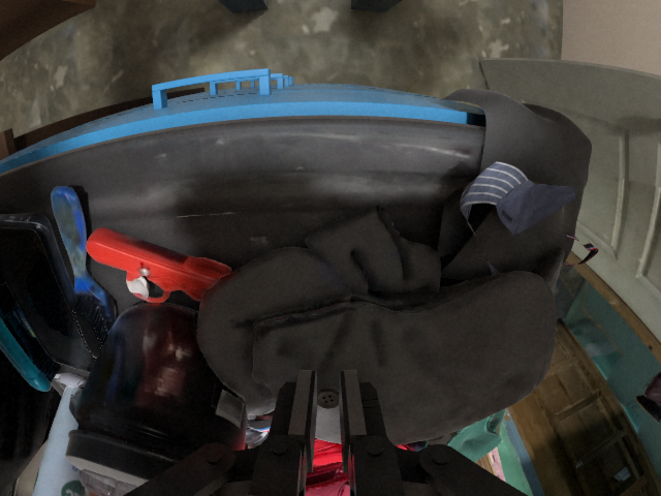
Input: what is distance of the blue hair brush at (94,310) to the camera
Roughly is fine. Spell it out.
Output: sixteen centimetres
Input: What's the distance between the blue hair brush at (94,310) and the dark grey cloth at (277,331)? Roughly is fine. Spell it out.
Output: fifteen centimetres
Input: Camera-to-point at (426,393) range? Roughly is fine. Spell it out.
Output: fifteen centimetres
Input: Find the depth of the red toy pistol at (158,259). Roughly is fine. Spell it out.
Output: fifteen centimetres
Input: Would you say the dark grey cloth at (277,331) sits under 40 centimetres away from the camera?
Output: yes
